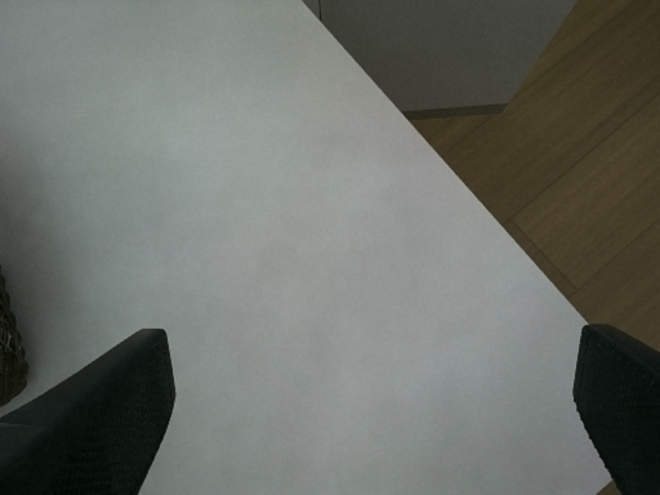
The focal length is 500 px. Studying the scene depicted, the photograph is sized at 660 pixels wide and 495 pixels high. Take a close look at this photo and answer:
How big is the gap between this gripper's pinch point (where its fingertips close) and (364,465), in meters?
0.249

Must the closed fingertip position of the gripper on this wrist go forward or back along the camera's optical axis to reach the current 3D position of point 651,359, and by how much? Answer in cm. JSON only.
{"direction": "back", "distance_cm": 2.6}

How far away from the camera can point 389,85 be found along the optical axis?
103.3 cm

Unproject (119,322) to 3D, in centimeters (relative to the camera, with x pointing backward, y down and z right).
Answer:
(-36.6, 5.5, -15.5)

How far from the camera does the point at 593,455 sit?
1.090ft

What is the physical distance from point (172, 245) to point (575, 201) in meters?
1.024

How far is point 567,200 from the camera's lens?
1.137 m

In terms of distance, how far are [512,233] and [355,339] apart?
2.860ft

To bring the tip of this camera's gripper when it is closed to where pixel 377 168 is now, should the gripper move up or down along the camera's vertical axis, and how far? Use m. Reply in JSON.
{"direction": "up", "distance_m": 0.087}

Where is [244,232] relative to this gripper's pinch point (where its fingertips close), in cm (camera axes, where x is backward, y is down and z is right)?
(-25.6, -3.8, -7.4)

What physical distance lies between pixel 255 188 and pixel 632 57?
1.213m

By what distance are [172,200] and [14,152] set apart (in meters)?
0.137

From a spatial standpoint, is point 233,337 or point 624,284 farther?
point 624,284

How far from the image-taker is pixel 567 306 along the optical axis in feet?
1.161

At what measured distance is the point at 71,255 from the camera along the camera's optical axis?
0.378 m

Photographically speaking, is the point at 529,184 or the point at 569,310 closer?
the point at 569,310

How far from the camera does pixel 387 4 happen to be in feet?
2.591

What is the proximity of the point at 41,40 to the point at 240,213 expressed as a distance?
23.3 centimetres

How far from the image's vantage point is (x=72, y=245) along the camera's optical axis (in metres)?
0.380

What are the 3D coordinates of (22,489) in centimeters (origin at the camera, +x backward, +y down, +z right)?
(-6.9, 3.3, -4.3)

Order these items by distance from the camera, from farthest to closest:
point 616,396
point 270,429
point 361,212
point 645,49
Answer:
1. point 645,49
2. point 361,212
3. point 270,429
4. point 616,396

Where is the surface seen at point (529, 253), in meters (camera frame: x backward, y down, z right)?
(-1.116, 0.013, 0.446)

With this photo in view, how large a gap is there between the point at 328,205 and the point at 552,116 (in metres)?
1.003

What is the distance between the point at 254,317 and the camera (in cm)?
36.2

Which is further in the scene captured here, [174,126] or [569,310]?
[174,126]

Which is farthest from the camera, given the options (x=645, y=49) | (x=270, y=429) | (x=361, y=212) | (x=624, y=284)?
(x=645, y=49)

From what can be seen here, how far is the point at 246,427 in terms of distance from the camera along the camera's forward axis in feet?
1.136
